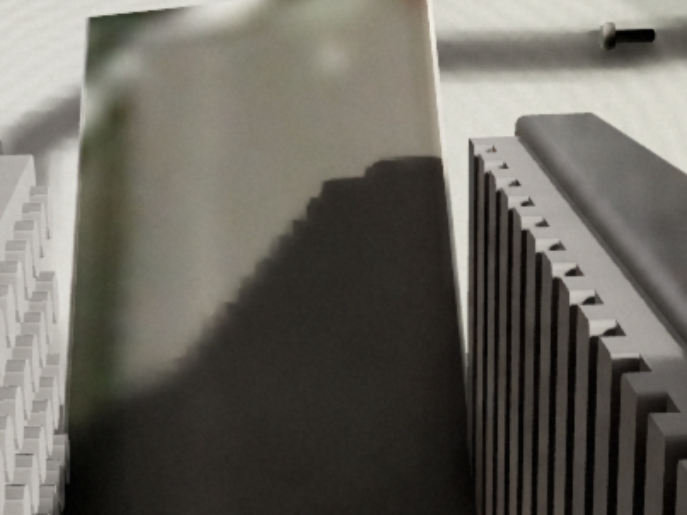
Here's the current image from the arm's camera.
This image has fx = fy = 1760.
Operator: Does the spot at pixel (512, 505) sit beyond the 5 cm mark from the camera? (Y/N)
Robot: Y
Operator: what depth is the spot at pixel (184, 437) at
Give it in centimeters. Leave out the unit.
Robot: 10.9
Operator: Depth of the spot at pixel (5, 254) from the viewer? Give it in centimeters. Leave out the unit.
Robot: 8.9
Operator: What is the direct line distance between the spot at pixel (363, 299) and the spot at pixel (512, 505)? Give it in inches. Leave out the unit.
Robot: 1.1
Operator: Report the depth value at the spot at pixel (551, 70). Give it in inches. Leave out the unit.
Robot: 9.6
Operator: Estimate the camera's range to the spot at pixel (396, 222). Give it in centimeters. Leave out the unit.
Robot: 12.0
